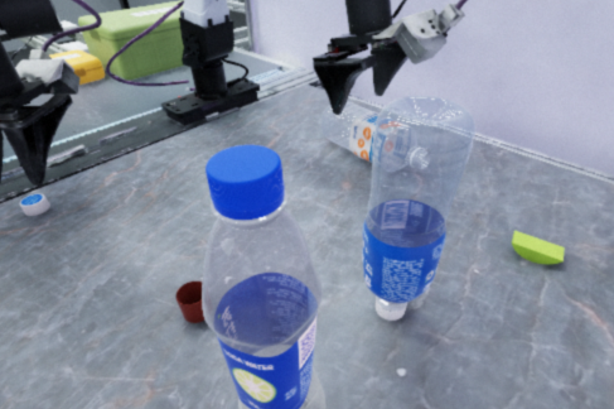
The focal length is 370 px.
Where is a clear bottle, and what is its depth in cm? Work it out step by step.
Pixel: (406, 220)
Endpoints: (370, 194), (449, 212)
Span in the image = sqrt((449 - 370)^2 + (212 - 194)^2) = 81 px
Physical span: about 6.0 cm
Depth = focal length * physical span / span in the image = 370 * 6.0 / 81 = 27.4 cm
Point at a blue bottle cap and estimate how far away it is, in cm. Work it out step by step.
Pixel: (241, 172)
Endpoints: (208, 184), (282, 172)
Span in the image = sqrt((282 - 208)^2 + (184 - 172)^2) = 75 px
Physical span: about 2.8 cm
Depth = focal length * physical span / span in the image = 370 * 2.8 / 75 = 13.8 cm
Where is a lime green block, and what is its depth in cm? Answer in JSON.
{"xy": [531, 249], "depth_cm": 41.4}
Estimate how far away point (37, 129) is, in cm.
45.4
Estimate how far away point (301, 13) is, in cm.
88.9
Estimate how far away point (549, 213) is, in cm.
48.9
